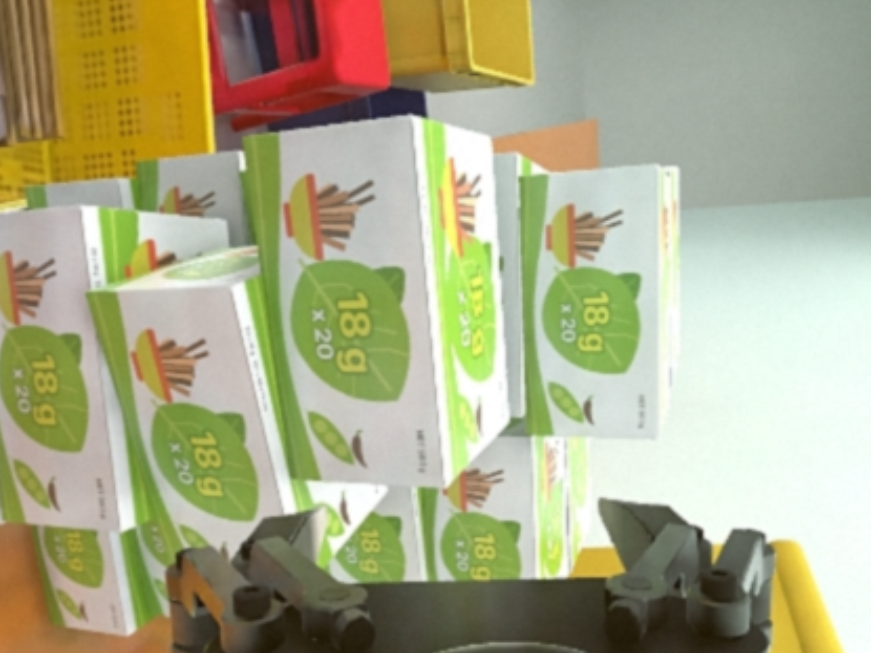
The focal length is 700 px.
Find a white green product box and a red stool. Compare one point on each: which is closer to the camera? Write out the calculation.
White green product box: at (345, 299), depth ≈ 27.0 cm
Red stool: at (341, 51), depth ≈ 133.3 cm
Compare the depths: 27.0 < 133.3
Closer to the camera: white green product box
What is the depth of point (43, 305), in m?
0.300
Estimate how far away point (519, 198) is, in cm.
36.6
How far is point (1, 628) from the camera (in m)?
0.480
